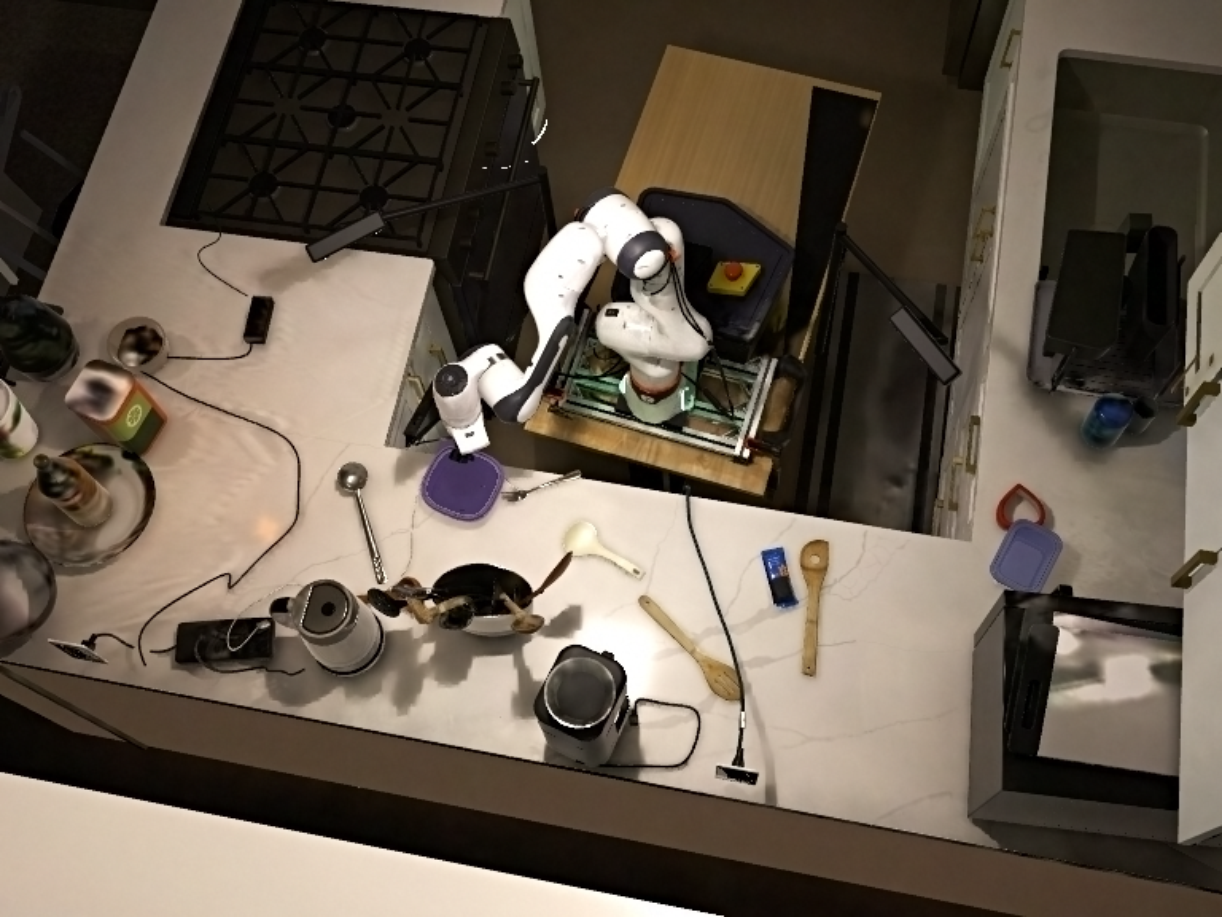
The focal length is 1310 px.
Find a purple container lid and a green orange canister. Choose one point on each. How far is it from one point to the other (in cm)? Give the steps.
Purple container lid: pixel (454, 484), depth ≈ 290.3 cm
Green orange canister: pixel (116, 387), depth ≈ 287.0 cm
Gap across the image ≈ 76.5 cm
Depth gap = 290.3 - 287.0 = 3.3 cm
Straight-line distance = sqrt(gap across the image^2 + depth gap^2) = sqrt(76.5^2 + 3.3^2) = 76.6 cm
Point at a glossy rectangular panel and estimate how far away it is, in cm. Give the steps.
Pixel: (1078, 672)
Edge pixels: (1018, 686), (1180, 709)
Apparent size = sqrt((1180 - 1018)^2 + (709 - 686)^2) = 164 px
Actual size ≈ 28.2 cm
Distance from the camera = focal length * actual size / apparent size = 1310 * 28.2 / 164 = 225.3 cm
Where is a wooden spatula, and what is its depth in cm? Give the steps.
Pixel: (812, 580)
Edge pixels: (814, 540), (814, 676)
Apparent size = 676 - 540 = 136 px
Actual size ≈ 30.1 cm
Distance from the camera = focal length * actual size / apparent size = 1310 * 30.1 / 136 = 289.9 cm
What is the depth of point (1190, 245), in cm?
339.5
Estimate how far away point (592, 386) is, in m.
3.212
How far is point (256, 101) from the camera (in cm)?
339.7
